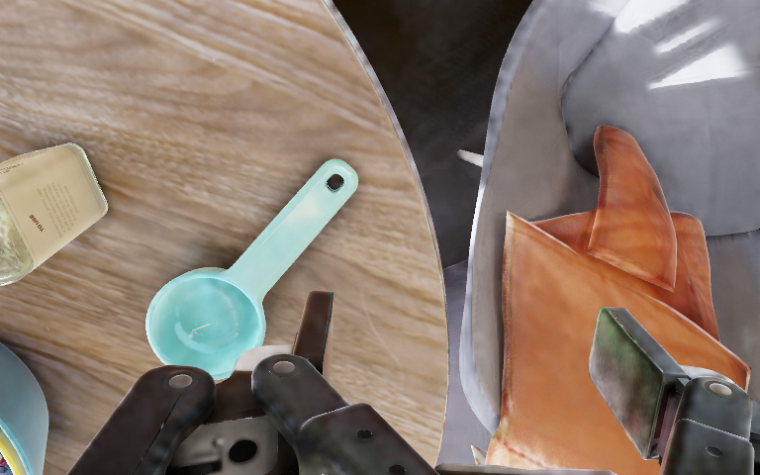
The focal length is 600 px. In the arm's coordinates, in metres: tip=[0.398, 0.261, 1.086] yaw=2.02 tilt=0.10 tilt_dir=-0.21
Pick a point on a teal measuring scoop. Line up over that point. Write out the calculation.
Teal measuring scoop: pixel (228, 321)
Spot straight below the gripper: (422, 22)
Error right in the image ≈ -0.114 m
Error up in the image ≈ -0.105 m
Image right, in the arm's axes = (cos(yaw), sin(yaw)) = (cos(2.02), sin(2.02)) = (-0.434, 0.901)
Image up, in the arm's axes = (-sin(yaw), cos(yaw)) = (-0.901, -0.434)
Move = error right × image right + error up × image up = -0.114 × (-0.434, 0.901) + (-0.105) × (-0.901, -0.434) = (0.144, -0.057) m
Target = tip + move = (0.398, 0.261) + (0.144, -0.057) = (0.542, 0.204) m
Length of the move = √(0.144² + (-0.057)²) = 0.155 m
Lined up already (within 0.02 m)? 0.155 ≥ 0.02, so no
